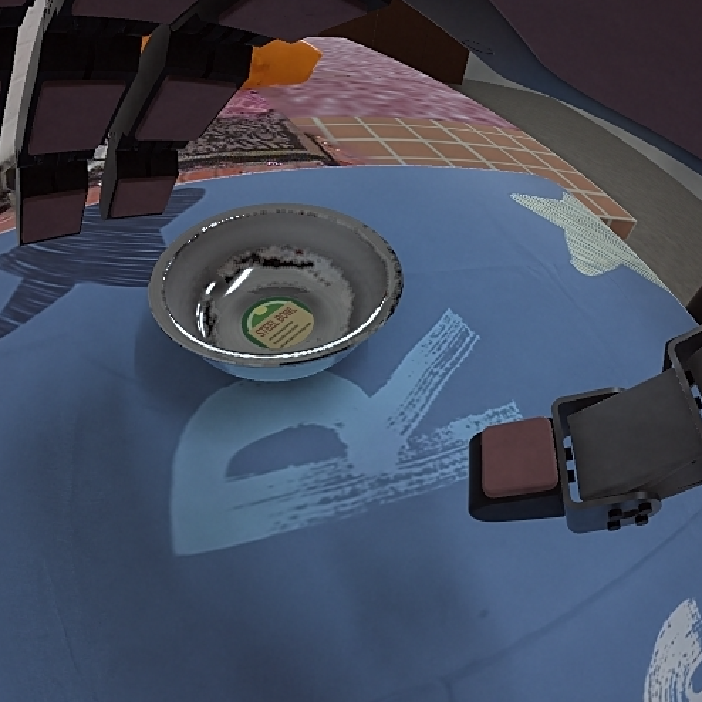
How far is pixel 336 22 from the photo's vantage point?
2.99 inches

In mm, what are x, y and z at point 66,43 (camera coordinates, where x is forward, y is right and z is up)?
(64, -70, 77)

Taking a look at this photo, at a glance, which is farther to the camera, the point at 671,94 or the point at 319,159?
the point at 319,159

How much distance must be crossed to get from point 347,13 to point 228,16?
0.027 meters

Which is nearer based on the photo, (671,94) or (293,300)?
(671,94)

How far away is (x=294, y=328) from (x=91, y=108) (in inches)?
6.98

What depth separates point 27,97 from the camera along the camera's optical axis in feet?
0.240

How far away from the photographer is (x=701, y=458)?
0.069 m

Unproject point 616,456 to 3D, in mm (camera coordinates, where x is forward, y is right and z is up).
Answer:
(87, 68, -26)

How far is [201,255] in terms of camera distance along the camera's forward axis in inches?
9.69

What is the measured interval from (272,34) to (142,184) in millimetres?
78

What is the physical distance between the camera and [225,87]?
0.340 feet

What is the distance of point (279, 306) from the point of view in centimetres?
26.1

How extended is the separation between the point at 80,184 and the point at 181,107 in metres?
0.047

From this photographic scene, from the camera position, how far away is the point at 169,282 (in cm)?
21.6

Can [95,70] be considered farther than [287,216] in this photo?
No

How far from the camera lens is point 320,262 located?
27.7 centimetres

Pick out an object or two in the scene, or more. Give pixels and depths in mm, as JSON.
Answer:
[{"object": "steel bowl", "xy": [313, 259], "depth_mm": 278}]
